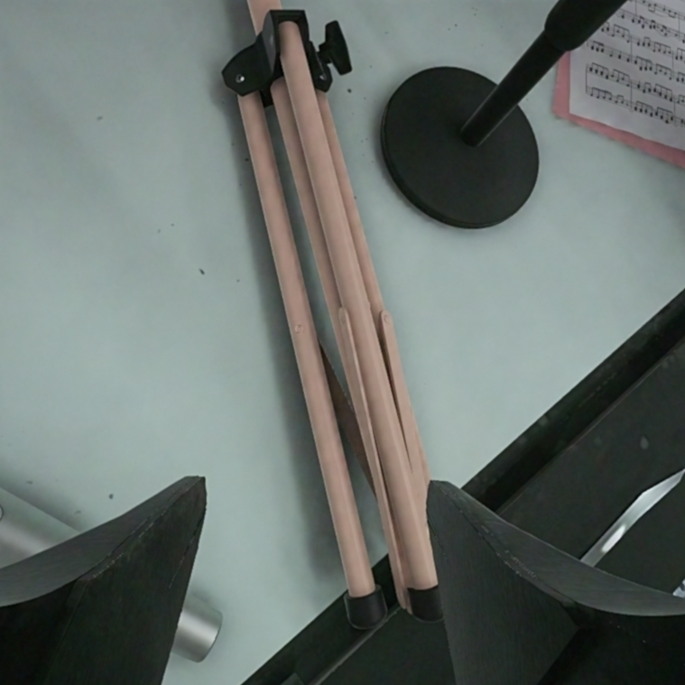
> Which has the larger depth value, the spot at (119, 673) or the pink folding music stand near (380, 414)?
The pink folding music stand near (380, 414)
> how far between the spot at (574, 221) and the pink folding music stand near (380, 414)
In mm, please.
~232 millimetres
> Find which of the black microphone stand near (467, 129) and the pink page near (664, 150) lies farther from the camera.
The pink page
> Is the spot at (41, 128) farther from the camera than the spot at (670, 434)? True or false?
False
